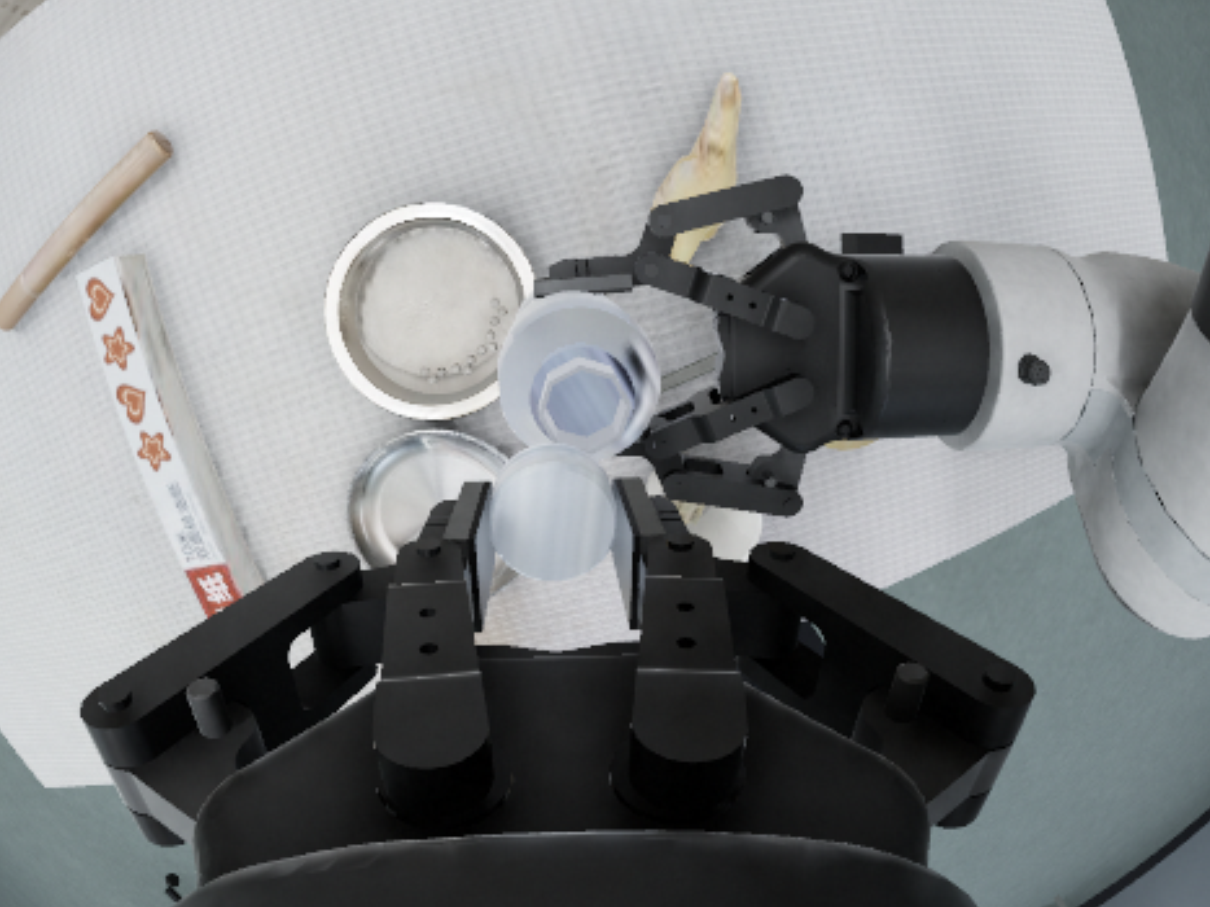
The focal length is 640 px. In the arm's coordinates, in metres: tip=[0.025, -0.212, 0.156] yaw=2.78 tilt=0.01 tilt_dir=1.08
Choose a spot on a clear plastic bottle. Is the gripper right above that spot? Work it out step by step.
Clear plastic bottle: pixel (558, 366)
Where the gripper would land: (551, 452)
Gap right in the image ≈ 0.002 m
Gap up in the image ≈ 0.031 m
Image right, in the arm's axes = (cos(yaw), sin(yaw)) = (cos(2.78), sin(2.78)) = (-0.935, 0.354)
Image up, in the arm's axes = (-sin(yaw), cos(yaw)) = (-0.354, -0.935)
Move = gap right × image right + gap up × image up = 0.002 × (-0.935, 0.354) + 0.031 × (-0.354, -0.935) = (-0.013, -0.028) m
Goal = tip + move = (0.025, -0.212) + (-0.013, -0.028) = (0.012, -0.240) m
Length of the move = √((-0.013)² + (-0.028)²) = 0.031 m
Lined up (within 0.02 m)? 0.031 ≥ 0.02, so no
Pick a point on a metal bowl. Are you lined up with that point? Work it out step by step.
Metal bowl: pixel (472, 221)
Where the gripper would land: (551, 452)
Gap right in the image ≈ -0.044 m
Gap up in the image ≈ 0.084 m
Image right, in the arm's axes = (cos(yaw), sin(yaw)) = (cos(2.78), sin(2.78)) = (-0.935, 0.354)
Image up, in the arm's axes = (-sin(yaw), cos(yaw)) = (-0.354, -0.935)
Move = gap right × image right + gap up × image up = -0.044 × (-0.935, 0.354) + 0.084 × (-0.354, -0.935) = (0.011, -0.094) m
Goal = tip + move = (0.025, -0.212) + (0.011, -0.094) = (0.036, -0.306) m
Length of the move = √(0.011² + (-0.094)²) = 0.095 m
Lined up (within 0.02 m)? 0.095 ≥ 0.02, so no
